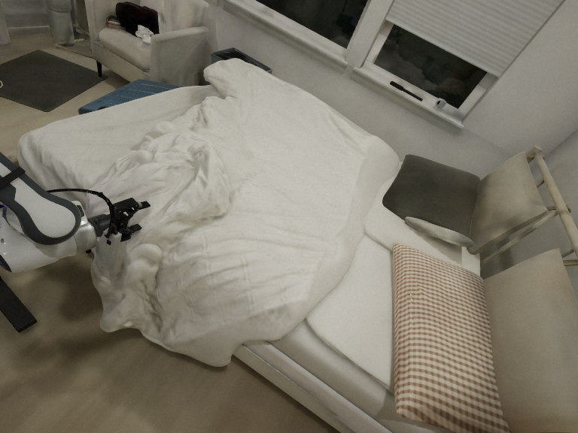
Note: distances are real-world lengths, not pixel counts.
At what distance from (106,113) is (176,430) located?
4.670 feet

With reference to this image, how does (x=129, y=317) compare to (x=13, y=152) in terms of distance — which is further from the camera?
(x=13, y=152)

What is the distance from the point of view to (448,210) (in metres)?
1.437

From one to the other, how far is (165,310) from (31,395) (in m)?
0.661

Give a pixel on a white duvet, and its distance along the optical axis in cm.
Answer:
[211, 252], 95.0 cm

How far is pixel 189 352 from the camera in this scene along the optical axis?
3.583 feet

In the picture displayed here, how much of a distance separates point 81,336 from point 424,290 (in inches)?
58.19

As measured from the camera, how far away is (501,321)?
93.2 centimetres

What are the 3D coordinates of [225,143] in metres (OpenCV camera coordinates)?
(-0.282, -0.325, 1.270)

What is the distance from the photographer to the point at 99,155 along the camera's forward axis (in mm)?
1141

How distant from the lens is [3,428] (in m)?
1.037

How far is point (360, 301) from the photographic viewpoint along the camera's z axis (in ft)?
3.539

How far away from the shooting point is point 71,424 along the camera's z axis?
1101mm

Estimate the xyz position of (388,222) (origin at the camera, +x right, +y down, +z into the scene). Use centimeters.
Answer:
(49.0, 3.1, 140.7)

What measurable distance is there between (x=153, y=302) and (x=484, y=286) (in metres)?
1.269

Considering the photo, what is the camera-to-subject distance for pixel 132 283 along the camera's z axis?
95.1cm

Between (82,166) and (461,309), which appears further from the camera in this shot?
(82,166)

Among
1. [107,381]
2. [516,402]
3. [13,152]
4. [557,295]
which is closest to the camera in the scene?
[516,402]
